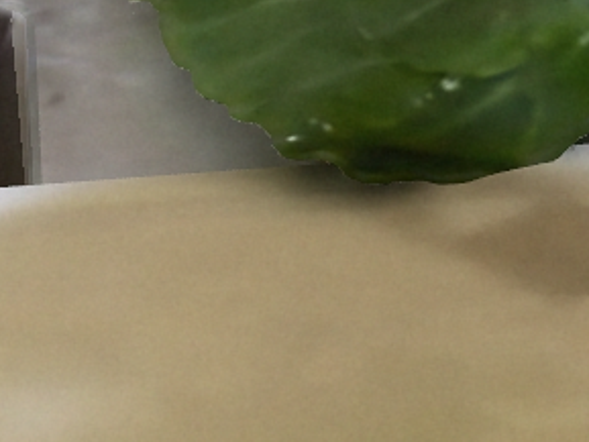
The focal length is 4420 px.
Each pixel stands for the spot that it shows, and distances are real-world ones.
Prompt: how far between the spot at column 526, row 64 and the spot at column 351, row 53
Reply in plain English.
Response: Roughly 0.04 m.

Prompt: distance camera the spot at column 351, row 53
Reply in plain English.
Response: That's 0.94 m.

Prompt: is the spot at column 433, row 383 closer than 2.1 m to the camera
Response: Yes

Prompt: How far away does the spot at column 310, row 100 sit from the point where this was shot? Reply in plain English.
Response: The depth is 0.93 m.

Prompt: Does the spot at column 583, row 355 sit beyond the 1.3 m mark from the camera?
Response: No

